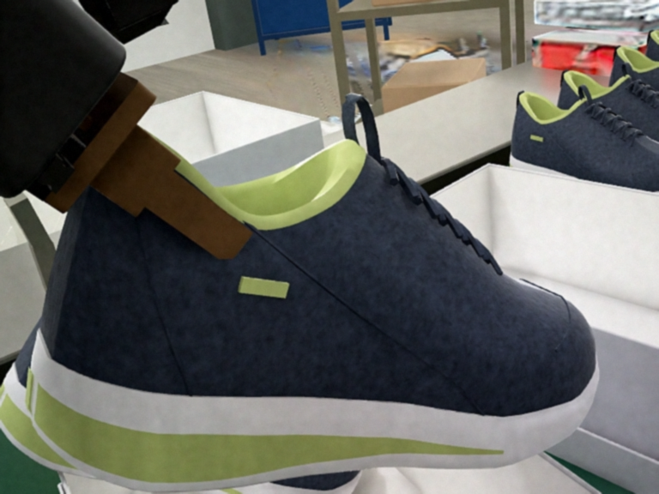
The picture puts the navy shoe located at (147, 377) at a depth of 0.228 m.
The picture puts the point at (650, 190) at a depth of 0.873 m.
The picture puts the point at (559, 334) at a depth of 0.317 m.
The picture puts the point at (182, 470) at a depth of 0.235 m.
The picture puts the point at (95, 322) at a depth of 0.227 m.
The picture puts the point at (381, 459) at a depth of 0.277 m.
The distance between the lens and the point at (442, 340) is 0.274 m.
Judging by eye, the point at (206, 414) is 0.235 m from the camera.
